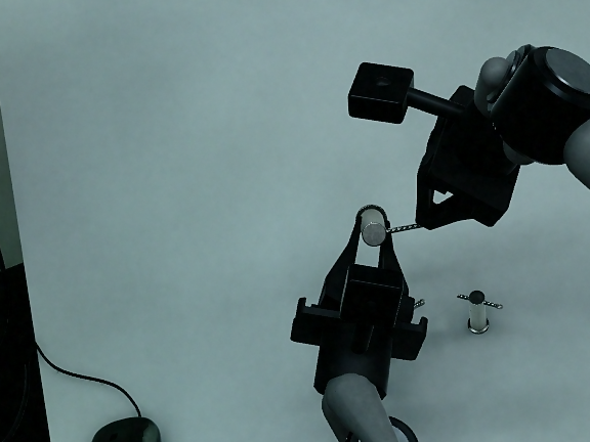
farther from viewpoint point x=452, y=215 vs point x=389, y=40 = point x=389, y=40
farther from viewpoint the wide silver metal pin @ x=373, y=225 vs point x=111, y=97 = point x=111, y=97
the thin silver metal pin @ x=476, y=316 depth from viewpoint (feet) = 5.5
lens-to-point x=397, y=57 distance (feet) = 6.0
